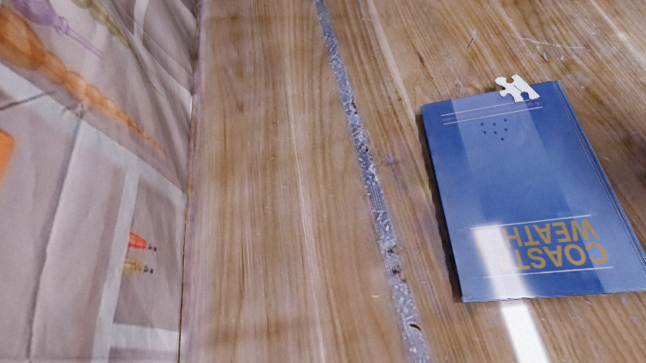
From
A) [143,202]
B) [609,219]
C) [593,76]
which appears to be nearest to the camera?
[609,219]

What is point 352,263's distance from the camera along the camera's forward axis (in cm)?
37.6

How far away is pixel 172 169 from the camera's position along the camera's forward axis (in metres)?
0.44

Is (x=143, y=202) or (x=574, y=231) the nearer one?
(x=574, y=231)

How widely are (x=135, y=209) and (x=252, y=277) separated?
0.16m

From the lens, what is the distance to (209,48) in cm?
62.5

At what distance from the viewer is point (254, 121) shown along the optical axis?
51.2 centimetres

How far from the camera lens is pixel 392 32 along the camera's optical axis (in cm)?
51.9

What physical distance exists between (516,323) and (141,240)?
1.307 feet

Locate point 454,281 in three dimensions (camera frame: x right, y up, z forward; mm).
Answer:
(141, -107, 341)

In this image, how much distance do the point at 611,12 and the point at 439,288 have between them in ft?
1.46

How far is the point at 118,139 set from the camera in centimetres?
35.4

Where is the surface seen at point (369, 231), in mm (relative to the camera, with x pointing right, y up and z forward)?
(57, -61, 387)

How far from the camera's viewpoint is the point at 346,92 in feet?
1.60

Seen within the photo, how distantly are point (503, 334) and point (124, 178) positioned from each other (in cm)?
42.6

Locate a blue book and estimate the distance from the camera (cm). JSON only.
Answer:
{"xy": [518, 225], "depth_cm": 32.7}

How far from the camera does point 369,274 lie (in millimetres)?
366

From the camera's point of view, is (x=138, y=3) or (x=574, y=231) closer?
(x=574, y=231)
